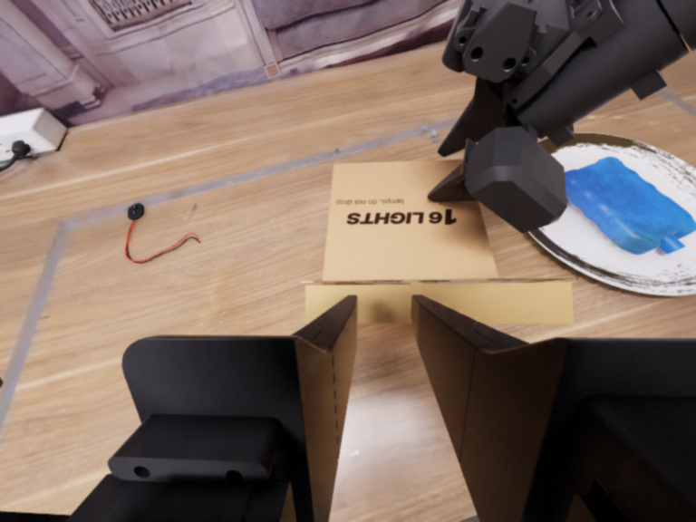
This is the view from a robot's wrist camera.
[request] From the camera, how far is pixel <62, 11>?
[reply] roughly 0.382 metres
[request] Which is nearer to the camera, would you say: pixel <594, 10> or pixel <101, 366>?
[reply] pixel <594, 10>
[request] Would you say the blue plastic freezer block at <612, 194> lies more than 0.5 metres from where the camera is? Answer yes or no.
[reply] no
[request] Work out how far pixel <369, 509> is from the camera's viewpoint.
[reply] roughly 0.213 metres
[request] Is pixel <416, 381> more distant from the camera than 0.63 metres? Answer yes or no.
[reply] no
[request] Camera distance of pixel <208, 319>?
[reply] roughly 0.301 metres
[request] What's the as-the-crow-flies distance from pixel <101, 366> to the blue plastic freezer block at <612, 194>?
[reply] roughly 0.649 metres
